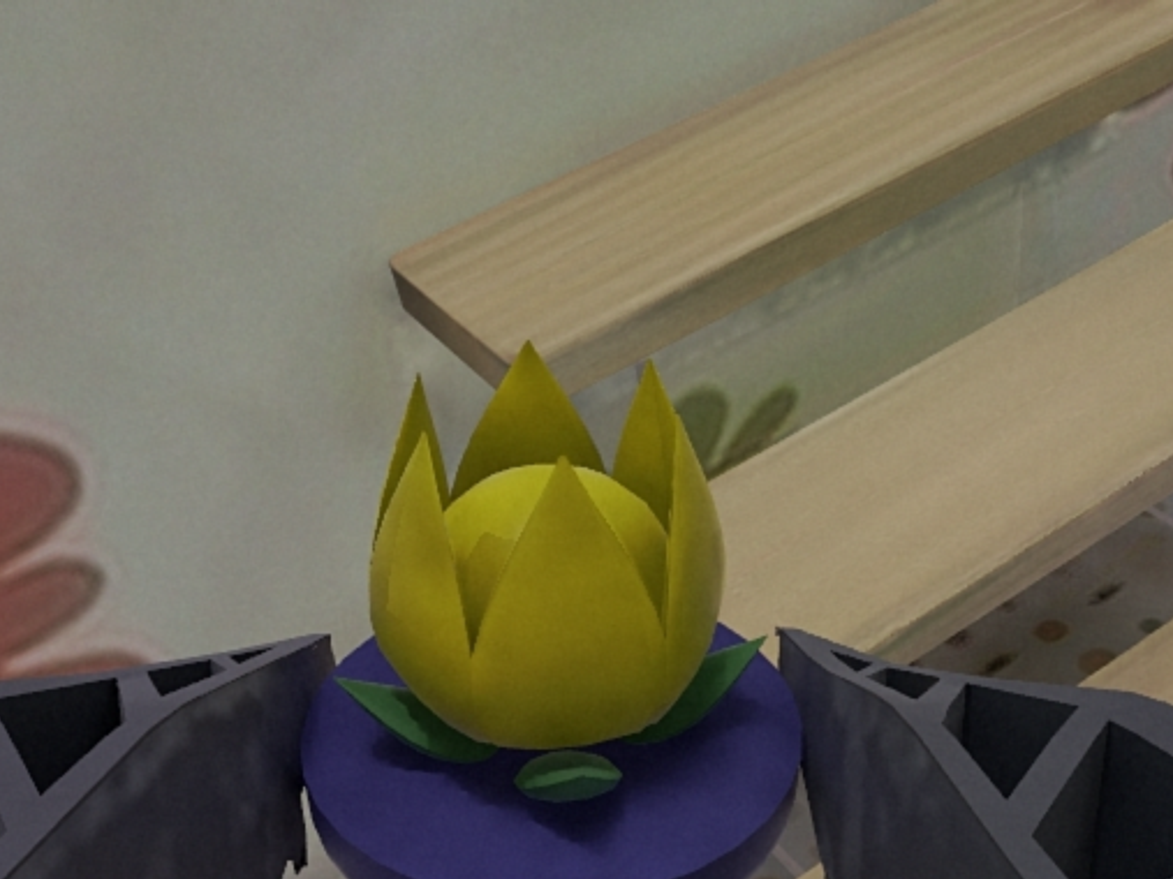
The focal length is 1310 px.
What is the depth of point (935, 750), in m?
0.069
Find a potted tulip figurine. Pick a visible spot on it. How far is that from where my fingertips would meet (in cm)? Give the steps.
Where the fingertips would meet: pixel (559, 723), depth ≈ 11.8 cm
Potted tulip figurine: pixel (493, 748), depth ≈ 10.0 cm
Ahead = object depth - fingertip depth = 10.0 - 11.8 = -1.8 cm
Right of the fingertips ≈ -0.4 cm
Down from the fingertips ≈ 0.0 cm
Distance = √(ahead² + right² + down²) = √((-1.8)² + (-0.4)² + 0.0²) = 1.8 cm
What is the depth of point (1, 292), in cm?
21.3
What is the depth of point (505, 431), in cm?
10.1
